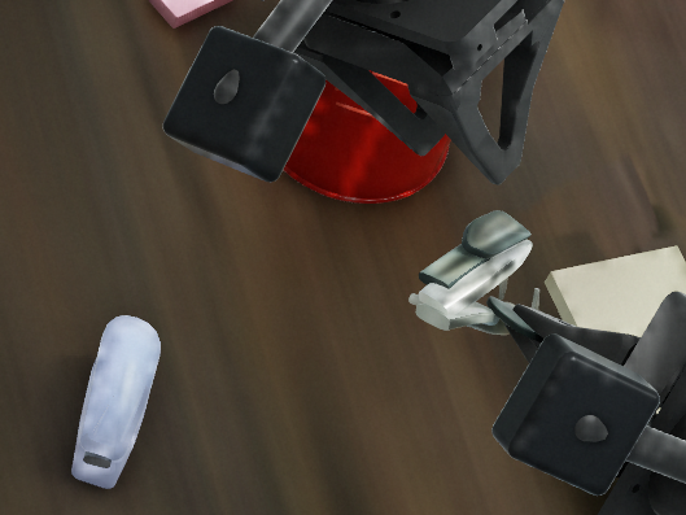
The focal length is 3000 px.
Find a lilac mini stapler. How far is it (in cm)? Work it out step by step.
Location: (114, 379)
Edges: (93, 485), (137, 318)
Span in the image = sqrt((137 - 93)^2 + (485 - 318)^2) = 173 px
Actual span ≈ 7.6 cm
Depth = focal length * actual span / span in the image = 3000 * 7.6 / 173 = 131.8 cm
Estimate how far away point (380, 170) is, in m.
1.428
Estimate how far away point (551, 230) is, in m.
1.471
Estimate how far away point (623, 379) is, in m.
1.009
